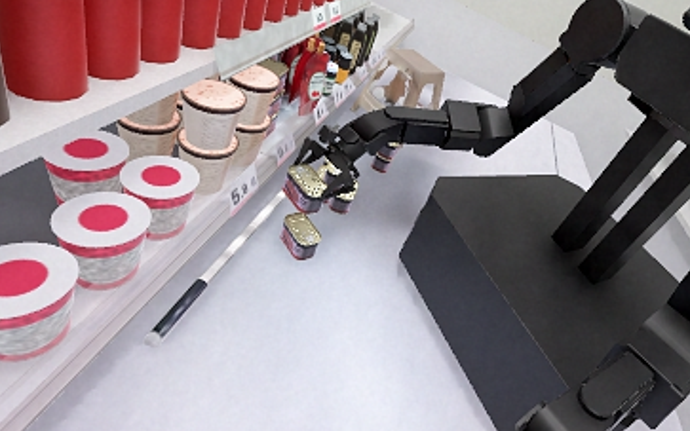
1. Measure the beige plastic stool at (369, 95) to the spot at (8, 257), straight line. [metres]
1.125 metres
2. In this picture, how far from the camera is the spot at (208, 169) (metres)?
0.825 metres
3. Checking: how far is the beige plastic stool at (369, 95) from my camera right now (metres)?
1.478 metres
